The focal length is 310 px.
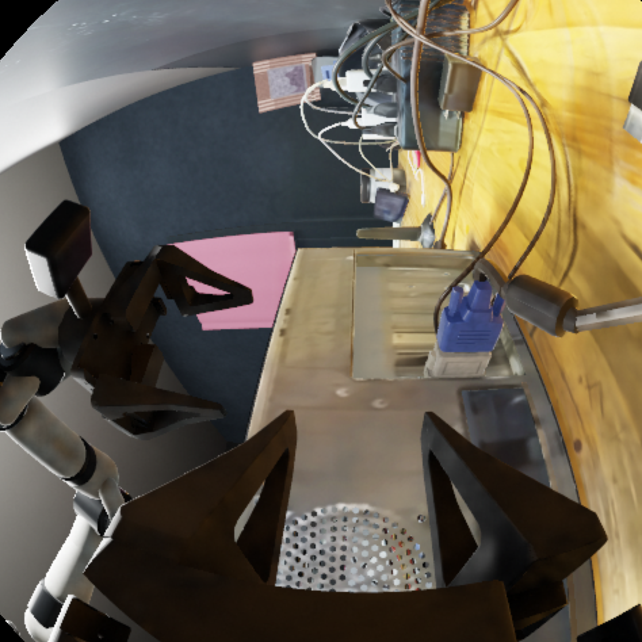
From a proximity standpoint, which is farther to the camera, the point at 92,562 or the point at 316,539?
the point at 316,539

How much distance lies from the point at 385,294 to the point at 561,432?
17.0 centimetres

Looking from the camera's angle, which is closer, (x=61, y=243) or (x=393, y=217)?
(x=61, y=243)

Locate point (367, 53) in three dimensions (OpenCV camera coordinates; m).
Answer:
(0.040, -0.282, 0.234)

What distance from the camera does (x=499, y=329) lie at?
14.2 cm

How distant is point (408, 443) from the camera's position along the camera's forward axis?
0.141 metres

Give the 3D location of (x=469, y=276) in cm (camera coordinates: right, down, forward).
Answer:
(13.6, -4.2, 25.9)

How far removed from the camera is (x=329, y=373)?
0.179 m

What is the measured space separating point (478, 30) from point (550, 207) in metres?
0.141

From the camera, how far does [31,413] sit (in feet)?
0.636

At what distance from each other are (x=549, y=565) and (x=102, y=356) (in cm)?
24.0

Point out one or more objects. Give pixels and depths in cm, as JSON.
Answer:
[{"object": "blue vga connector", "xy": [466, 324], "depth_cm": 14.2}]

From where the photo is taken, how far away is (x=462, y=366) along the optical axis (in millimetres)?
164

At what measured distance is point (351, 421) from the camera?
6.08 inches

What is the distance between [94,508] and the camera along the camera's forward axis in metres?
0.295

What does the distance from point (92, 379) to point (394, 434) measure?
0.606 ft

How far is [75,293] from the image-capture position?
158 mm

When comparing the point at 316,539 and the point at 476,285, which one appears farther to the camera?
the point at 476,285
